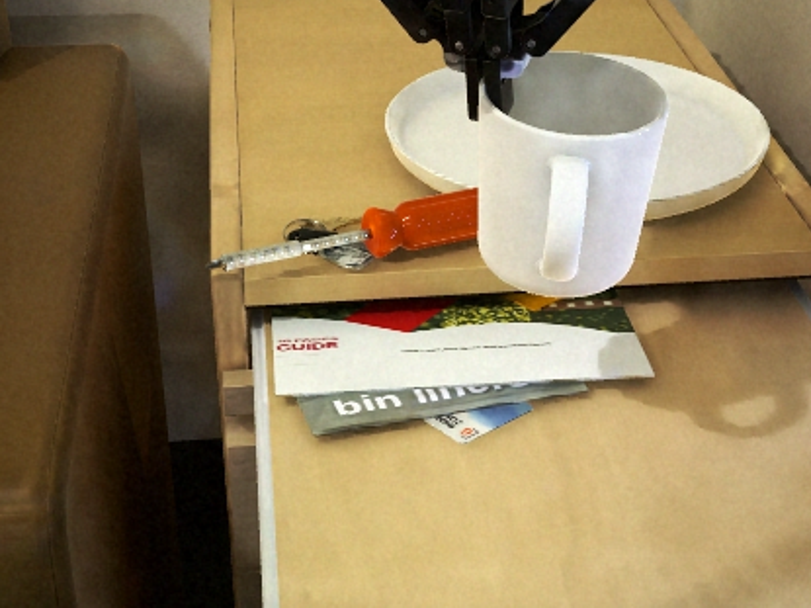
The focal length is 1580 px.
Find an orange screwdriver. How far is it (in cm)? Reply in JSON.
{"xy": [385, 231], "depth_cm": 93.4}
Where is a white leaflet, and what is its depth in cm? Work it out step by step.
Pixel: (426, 358)
Edges: (273, 352), (634, 333)
Apparent size = sqrt((634 - 273)**2 + (352 - 333)**2) = 361 px
True size ~ 21.2 cm
Distance = focal length * true size / apparent size = 1580 * 21.2 / 361 = 92.8 cm
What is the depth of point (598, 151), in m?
0.73
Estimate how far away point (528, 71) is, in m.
0.80
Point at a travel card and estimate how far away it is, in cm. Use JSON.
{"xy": [468, 421], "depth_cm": 86.1}
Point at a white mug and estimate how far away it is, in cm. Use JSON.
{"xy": [571, 198], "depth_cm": 70.8}
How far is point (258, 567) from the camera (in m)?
1.01
